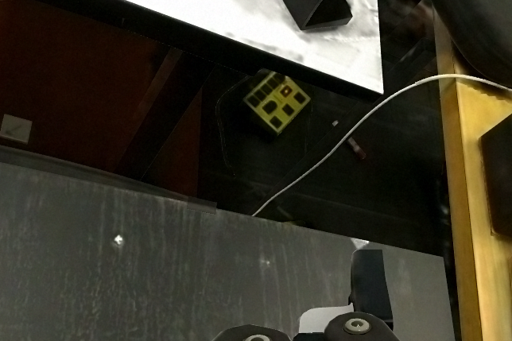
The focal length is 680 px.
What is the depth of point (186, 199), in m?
1.096
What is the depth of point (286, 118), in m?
1.632
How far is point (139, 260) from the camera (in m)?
0.510
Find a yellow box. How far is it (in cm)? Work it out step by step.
Position in the image: (278, 107)
Opposite edges: (252, 89), (287, 125)
Span in pixels = √((287 - 252)² + (125 - 89)²) = 50 px
Real span ≈ 11.8 cm
Depth = focal length × real span / span in pixels = 680 × 11.8 / 50 = 160.5 cm
